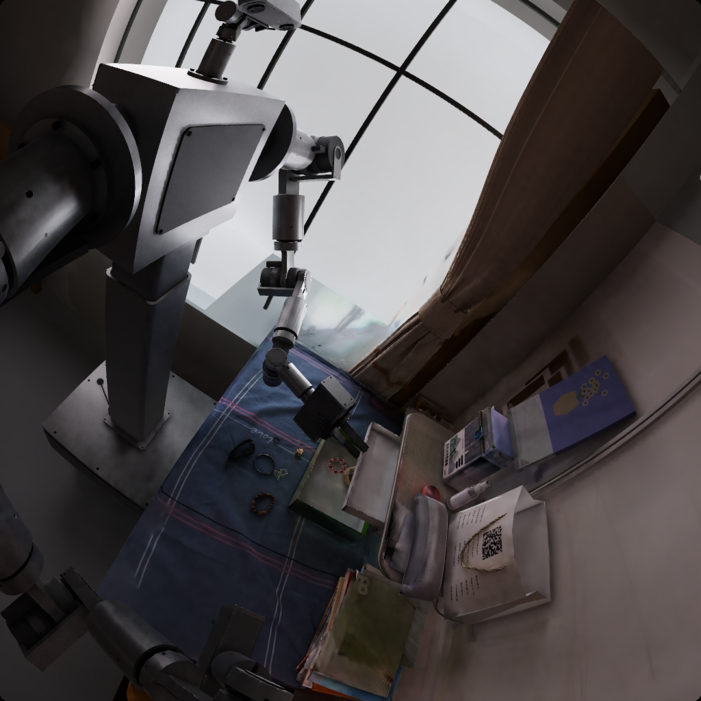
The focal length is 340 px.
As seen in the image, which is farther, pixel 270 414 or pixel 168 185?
pixel 270 414

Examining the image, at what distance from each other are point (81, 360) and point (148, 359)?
1.141 metres

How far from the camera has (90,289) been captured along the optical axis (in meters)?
1.371

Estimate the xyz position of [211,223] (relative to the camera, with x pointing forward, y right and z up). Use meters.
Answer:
(0.608, -0.278, 0.254)

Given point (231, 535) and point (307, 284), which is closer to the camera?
point (231, 535)

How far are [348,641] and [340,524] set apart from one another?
302mm

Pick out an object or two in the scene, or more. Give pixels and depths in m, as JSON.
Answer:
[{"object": "green booklet", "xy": [380, 615], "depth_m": 0.590}, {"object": "grey pouch", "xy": [417, 580], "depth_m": 0.544}, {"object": "storage case", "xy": [461, 454], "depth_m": 0.779}, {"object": "white paper bag", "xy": [483, 539], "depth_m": 0.561}]

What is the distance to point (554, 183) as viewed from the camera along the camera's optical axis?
671 mm

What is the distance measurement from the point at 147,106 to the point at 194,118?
0.228 ft

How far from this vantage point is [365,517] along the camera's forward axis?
653mm

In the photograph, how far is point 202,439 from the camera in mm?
804

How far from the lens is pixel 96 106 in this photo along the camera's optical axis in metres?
0.205

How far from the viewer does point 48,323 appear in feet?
4.458

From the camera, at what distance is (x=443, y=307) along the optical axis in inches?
37.11

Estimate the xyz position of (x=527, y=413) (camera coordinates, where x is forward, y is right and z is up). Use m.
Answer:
(0.750, 0.437, -0.156)

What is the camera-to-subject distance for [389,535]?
2.030ft

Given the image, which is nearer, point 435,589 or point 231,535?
point 435,589

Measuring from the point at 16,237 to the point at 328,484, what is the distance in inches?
35.39
